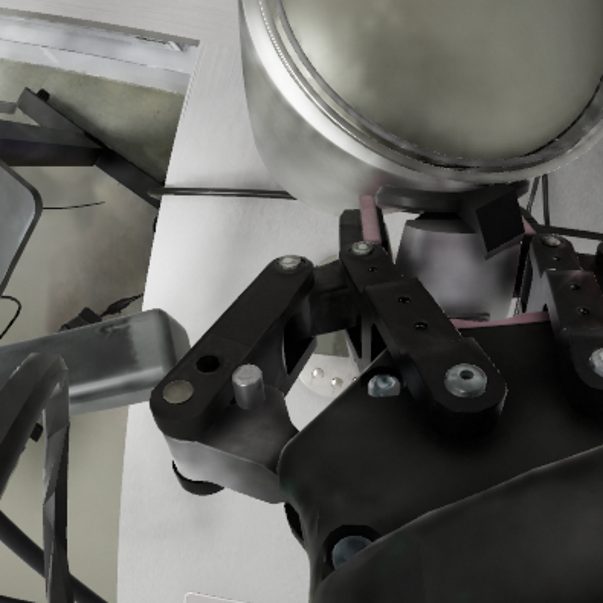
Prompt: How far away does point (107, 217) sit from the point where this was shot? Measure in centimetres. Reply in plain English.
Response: Relative to the camera, point (107, 217) sits at a depth of 142 centimetres.

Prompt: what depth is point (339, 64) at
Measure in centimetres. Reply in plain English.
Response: In camera coordinates, point (339, 64) has a depth of 10 centimetres.

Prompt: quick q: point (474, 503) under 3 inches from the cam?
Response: yes

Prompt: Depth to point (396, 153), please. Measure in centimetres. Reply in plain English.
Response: Point (396, 153) has a depth from the camera of 11 centimetres.

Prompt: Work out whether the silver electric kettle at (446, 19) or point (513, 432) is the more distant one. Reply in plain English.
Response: Depth comparison of the silver electric kettle at (446, 19) and point (513, 432): the farther is the silver electric kettle at (446, 19).

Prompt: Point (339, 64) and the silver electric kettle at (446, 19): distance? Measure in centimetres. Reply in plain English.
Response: Measured in 3D, the distance from point (339, 64) to the silver electric kettle at (446, 19) is 3 centimetres.

